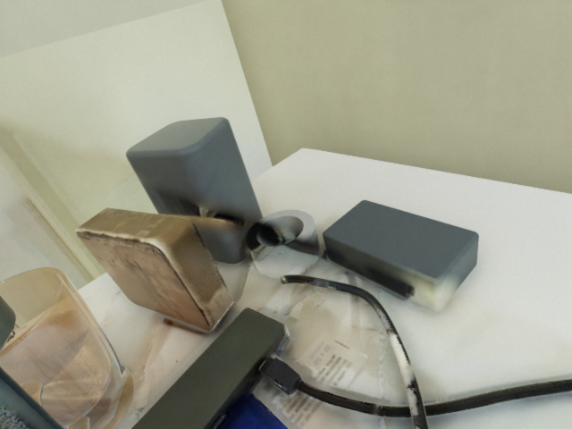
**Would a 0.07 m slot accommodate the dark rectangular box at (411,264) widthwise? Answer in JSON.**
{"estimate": true}

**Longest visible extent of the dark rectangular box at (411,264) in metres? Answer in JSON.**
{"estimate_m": 0.079}

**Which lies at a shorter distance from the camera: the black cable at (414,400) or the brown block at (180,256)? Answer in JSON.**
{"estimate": "black cable"}

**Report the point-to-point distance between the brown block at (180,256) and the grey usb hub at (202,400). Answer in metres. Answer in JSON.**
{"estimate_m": 0.068}

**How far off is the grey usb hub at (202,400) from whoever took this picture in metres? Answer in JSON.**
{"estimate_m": 0.150}

